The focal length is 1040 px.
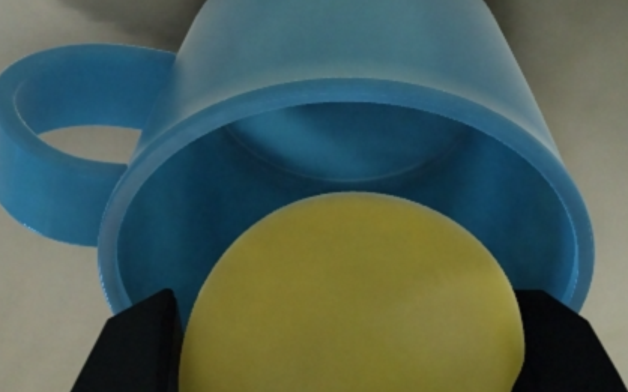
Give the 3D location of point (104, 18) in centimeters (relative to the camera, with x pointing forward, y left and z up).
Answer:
(14.6, 2.9, 2.5)

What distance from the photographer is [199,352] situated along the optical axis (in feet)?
0.32

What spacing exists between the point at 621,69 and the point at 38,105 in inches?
3.21

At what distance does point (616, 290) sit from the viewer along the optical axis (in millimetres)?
183

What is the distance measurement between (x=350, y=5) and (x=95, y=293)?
91 millimetres

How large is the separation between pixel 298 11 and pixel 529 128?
2.9cm

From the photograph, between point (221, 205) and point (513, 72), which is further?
point (221, 205)

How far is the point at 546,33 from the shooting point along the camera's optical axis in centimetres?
14.6

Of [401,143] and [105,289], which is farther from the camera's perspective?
[401,143]

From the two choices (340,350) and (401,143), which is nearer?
(340,350)

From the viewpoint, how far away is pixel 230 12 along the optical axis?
4.89 inches

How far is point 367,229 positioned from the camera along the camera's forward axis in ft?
0.30

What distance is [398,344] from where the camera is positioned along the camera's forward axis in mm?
90

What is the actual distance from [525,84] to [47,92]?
0.06m

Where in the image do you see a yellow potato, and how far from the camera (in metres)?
[379,302], 0.090 metres

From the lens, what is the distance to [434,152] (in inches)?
6.26

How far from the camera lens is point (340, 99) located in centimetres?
10.2

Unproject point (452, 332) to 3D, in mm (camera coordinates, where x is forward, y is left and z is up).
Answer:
(92, -12, -12)
